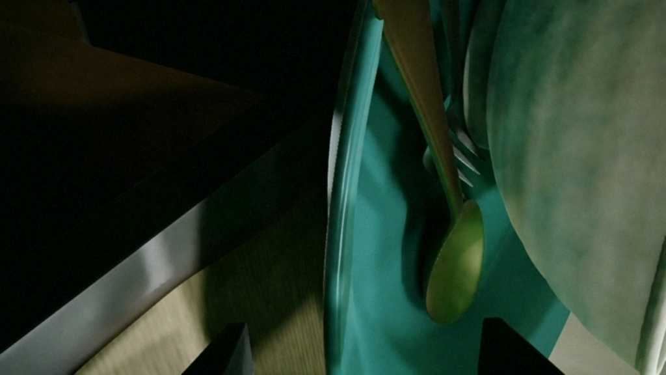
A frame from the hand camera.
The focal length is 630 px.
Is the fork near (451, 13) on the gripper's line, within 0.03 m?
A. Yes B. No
B
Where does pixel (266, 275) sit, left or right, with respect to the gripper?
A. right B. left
B
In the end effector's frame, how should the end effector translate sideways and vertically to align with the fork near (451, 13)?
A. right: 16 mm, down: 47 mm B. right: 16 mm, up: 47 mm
B
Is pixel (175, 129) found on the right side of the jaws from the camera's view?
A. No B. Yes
A
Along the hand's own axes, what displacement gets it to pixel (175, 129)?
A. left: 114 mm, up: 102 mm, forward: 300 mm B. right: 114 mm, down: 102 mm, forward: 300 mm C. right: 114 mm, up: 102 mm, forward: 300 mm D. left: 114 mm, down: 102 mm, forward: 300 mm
D
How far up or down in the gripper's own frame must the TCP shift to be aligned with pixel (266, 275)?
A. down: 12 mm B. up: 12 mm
A
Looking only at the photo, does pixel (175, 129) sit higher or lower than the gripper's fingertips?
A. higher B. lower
A
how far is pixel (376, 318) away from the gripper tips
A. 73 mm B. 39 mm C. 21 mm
A
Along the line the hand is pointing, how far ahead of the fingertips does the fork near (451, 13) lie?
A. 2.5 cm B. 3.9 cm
B
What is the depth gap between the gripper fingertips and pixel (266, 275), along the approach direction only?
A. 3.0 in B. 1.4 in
B
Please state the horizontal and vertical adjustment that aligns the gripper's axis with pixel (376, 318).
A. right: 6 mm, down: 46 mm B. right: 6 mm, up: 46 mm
A
